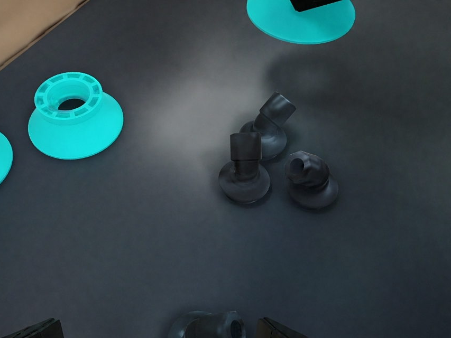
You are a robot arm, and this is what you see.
How far would my fingertips travel in a straight line to get to the dark grey bent fitting at column 239, row 177?
Answer:
About 13.3 centimetres from the dark grey bent fitting at column 239, row 177.
How far would my fingertips travel in a straight line to get to the dark grey angled fitting at column 320, row 191?
Answer:
About 15.0 centimetres from the dark grey angled fitting at column 320, row 191.
